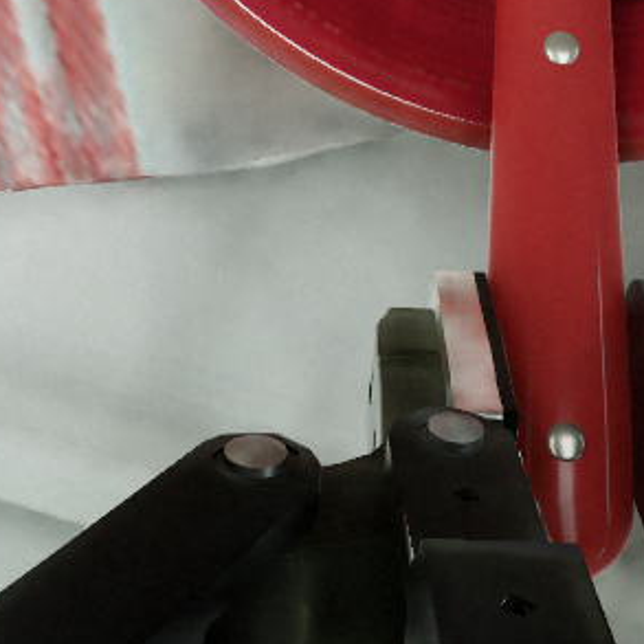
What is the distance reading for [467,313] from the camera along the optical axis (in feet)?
0.50

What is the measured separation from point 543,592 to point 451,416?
29mm

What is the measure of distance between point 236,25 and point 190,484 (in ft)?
0.28

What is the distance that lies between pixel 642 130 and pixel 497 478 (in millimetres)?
81

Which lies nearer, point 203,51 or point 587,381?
point 587,381

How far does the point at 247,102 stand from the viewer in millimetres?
237

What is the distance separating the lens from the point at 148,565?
0.11 metres

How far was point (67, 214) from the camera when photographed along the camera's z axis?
24.6 cm

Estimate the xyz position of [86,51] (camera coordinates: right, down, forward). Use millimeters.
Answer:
(-41, -47, 235)

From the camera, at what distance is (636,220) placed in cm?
24.5

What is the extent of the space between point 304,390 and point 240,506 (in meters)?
0.14

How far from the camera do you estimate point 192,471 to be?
0.385 ft

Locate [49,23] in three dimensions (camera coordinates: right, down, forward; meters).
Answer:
(-0.047, -0.052, 0.233)

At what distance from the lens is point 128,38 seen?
23.4cm

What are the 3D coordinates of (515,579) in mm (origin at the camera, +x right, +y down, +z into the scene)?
(14, 18, 98)

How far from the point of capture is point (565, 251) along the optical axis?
0.16 meters

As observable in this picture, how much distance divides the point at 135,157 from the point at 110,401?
4.5cm

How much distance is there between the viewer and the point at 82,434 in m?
0.24

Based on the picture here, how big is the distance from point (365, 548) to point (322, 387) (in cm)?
13.5
